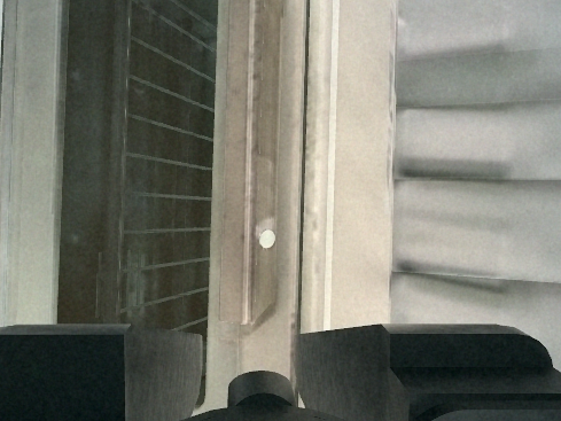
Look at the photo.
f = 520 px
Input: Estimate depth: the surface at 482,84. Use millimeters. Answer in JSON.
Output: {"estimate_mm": 489}
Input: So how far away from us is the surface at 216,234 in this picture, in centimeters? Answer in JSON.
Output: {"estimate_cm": 22}
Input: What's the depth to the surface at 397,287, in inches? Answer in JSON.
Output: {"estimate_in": 19}
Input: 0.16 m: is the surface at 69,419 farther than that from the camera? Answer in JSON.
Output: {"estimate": false}
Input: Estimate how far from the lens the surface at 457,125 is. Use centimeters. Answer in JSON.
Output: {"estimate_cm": 47}
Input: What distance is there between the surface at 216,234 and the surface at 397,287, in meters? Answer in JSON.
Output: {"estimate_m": 0.30}
